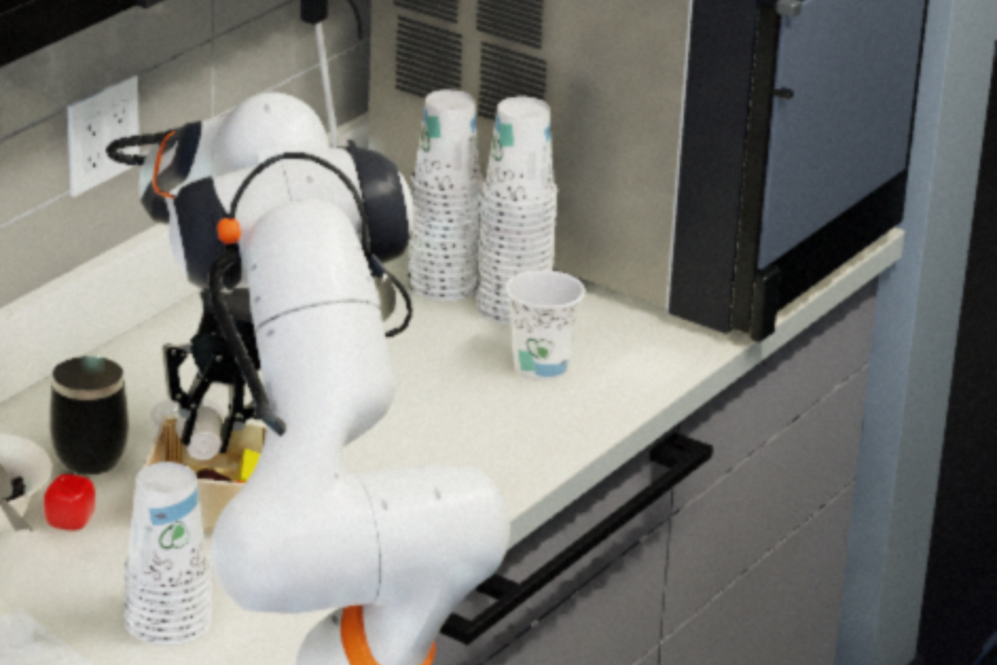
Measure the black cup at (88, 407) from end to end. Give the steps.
True size ≈ 13.2 cm
Edges: (88, 355), (88, 476)
Size in the image = 476 - 355 = 121 px
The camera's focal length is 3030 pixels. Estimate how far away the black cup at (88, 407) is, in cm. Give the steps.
Distance = focal length × true size / size in the image = 3030 × 13.2 / 121 = 330.5 cm
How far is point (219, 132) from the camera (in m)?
2.81
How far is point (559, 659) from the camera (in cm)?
348.6
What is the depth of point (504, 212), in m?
3.54
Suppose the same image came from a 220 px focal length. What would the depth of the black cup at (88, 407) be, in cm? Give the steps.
Distance = focal length × true size / size in the image = 220 × 13.2 / 121 = 24.0 cm
